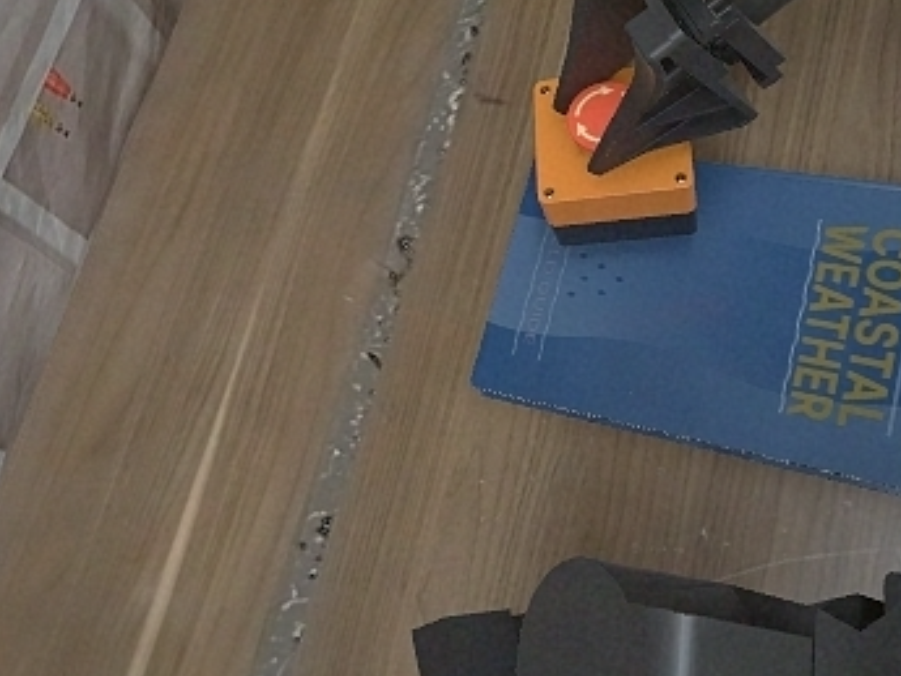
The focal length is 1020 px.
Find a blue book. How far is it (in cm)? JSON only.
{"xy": [844, 384], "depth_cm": 52.8}
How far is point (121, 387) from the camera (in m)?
0.751
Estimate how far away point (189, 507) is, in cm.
69.4
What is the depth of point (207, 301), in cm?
74.5
